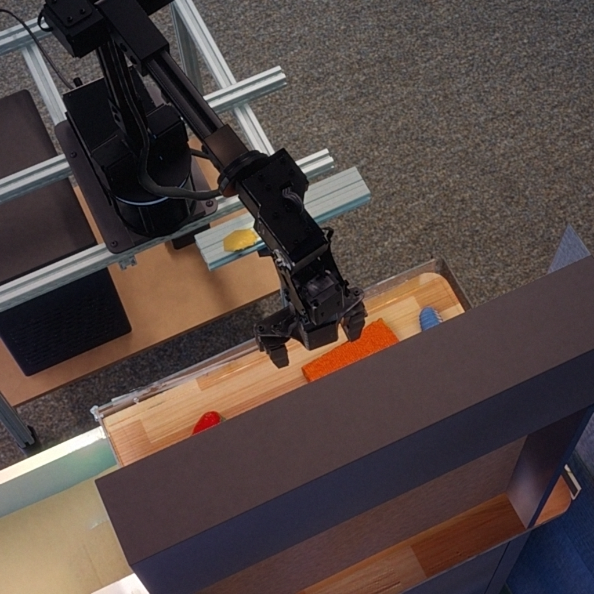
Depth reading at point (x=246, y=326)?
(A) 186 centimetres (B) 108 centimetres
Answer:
A
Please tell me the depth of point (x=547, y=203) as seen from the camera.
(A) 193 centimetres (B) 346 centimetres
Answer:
A
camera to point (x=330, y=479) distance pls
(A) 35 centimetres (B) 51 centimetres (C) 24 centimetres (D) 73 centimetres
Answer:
D
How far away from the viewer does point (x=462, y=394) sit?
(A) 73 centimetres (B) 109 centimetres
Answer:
A
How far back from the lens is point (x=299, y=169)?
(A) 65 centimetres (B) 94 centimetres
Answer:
B
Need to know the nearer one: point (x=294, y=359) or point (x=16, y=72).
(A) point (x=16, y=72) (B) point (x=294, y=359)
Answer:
B
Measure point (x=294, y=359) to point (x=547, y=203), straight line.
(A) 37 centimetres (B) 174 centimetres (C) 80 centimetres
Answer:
C
